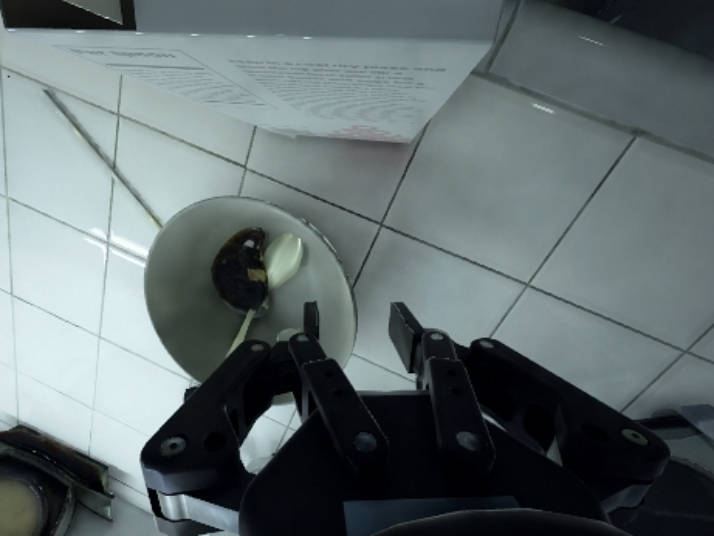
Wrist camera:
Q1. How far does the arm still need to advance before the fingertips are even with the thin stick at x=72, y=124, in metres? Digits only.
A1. 0.123

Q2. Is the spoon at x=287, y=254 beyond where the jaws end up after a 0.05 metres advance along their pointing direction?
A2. Yes

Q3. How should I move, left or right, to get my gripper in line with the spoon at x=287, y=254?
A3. left

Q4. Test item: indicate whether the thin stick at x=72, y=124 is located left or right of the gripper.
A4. left

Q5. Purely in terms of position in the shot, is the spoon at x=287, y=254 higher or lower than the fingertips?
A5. Higher

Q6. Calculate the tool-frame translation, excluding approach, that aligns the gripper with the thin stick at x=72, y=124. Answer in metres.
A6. left by 0.214, up by 0.112

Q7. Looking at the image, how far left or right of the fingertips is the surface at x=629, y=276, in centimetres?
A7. right by 18.6

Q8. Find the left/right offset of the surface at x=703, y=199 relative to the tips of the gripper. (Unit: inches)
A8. right by 8.2

